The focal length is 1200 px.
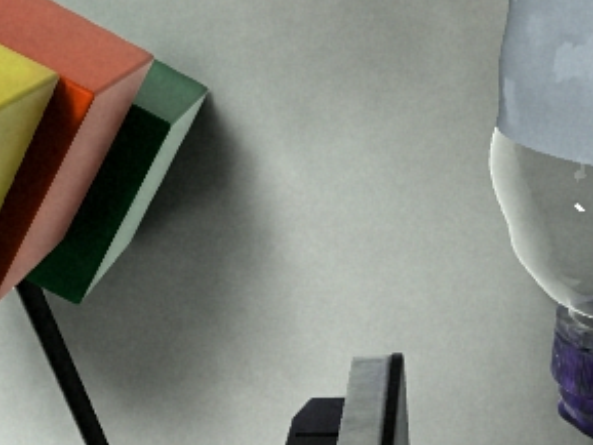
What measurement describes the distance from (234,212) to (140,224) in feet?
0.09

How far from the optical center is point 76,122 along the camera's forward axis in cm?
22.3

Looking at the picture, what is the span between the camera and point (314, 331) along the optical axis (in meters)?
0.34

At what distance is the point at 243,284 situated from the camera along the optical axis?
1.103 feet

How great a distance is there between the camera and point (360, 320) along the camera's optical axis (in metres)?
0.34

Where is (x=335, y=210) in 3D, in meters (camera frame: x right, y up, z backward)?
(0.011, 0.003, -0.327)

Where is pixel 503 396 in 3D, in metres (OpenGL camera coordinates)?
(0.059, -0.050, -0.338)

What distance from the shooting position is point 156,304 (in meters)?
0.34

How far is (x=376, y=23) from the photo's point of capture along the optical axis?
1.023ft

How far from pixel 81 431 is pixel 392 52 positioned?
0.470 feet

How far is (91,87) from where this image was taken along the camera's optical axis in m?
0.22

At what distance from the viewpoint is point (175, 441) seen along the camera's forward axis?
0.35 meters

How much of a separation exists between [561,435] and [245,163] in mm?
119
